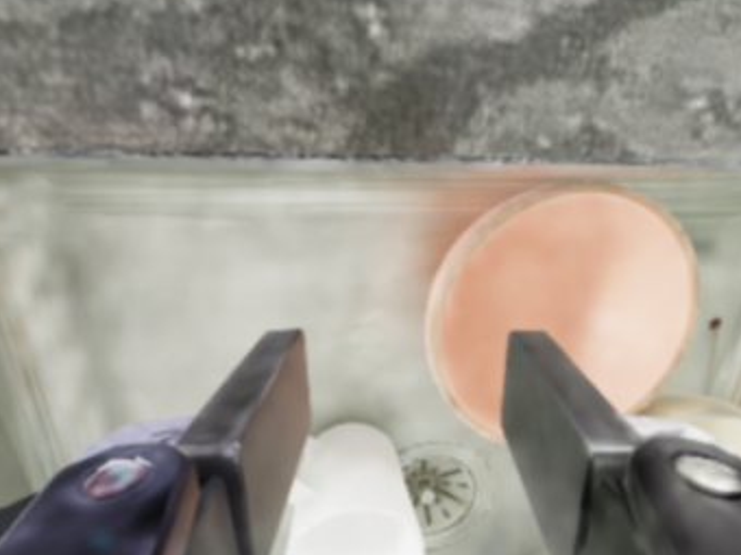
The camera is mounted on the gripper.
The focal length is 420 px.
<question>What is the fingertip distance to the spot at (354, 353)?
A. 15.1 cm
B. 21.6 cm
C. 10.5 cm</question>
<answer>B</answer>
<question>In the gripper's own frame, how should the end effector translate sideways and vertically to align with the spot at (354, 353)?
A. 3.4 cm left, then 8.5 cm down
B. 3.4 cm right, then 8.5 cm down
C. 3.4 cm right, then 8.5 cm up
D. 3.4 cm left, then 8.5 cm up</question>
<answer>A</answer>
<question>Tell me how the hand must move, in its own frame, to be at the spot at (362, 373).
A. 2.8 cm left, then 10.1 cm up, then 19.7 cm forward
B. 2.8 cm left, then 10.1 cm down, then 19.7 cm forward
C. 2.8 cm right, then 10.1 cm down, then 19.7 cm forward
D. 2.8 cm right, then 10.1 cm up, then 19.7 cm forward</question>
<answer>B</answer>
